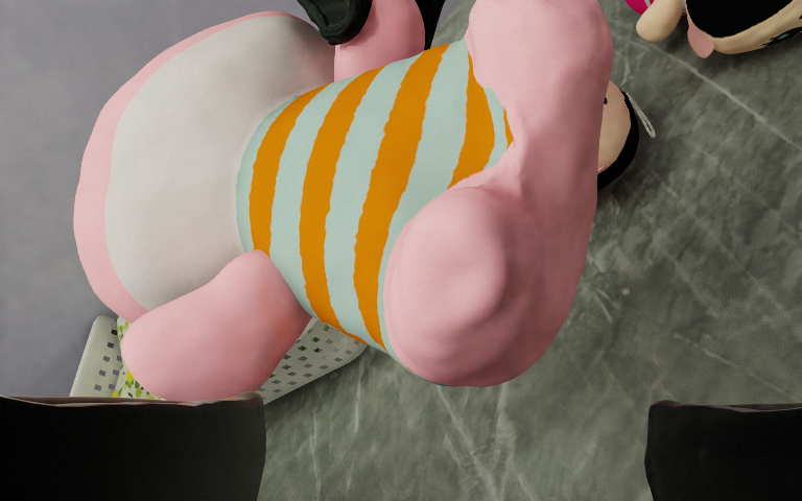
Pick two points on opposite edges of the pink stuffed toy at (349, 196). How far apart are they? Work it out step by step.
Actual span: about 14.3 cm
Edge pixels: (74, 210), (597, 185)
Span in the image = sqrt((597 - 74)^2 + (210 - 185)^2) = 524 px
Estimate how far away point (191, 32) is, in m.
0.620
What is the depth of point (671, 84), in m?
0.480
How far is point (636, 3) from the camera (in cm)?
49.9
